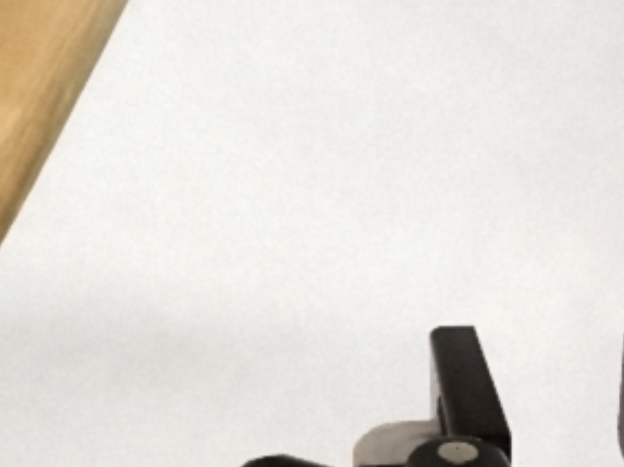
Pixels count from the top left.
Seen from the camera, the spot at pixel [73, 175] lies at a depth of 24.8 cm.
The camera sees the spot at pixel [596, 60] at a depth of 26.7 cm.
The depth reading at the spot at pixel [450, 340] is 15.5 cm.
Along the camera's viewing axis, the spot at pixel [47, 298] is 24.9 cm out.
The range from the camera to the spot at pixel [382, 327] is 26.2 cm.
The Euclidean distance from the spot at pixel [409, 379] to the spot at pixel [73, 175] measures 9.5 cm.
